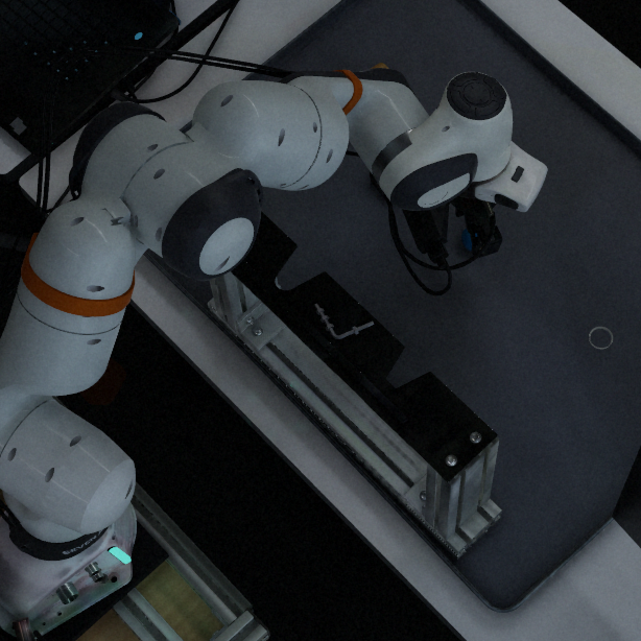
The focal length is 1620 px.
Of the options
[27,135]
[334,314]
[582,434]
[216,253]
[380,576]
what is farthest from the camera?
[380,576]

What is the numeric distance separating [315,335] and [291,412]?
281 millimetres

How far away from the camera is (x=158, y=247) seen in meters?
1.588

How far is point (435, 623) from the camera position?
2.714 metres

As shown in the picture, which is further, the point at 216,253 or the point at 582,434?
the point at 582,434

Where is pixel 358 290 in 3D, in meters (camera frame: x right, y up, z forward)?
(0.052, 0.041, 2.203)

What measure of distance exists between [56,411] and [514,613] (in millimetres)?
664

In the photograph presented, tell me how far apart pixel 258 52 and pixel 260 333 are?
0.469 metres

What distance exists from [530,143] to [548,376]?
35.2 centimetres

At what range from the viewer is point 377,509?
208.2cm

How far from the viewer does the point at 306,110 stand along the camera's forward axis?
1662mm

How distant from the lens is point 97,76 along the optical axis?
2.308 m

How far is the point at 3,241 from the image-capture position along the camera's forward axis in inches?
117.57

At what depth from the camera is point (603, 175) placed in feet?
7.373

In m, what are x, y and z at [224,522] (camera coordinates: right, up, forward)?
(-0.165, -0.350, 2.799)

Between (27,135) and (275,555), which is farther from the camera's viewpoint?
(275,555)

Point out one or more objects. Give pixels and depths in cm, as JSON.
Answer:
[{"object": "aluminium rack", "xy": [445, 458], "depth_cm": 182.0}]

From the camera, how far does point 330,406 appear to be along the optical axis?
210.8 cm
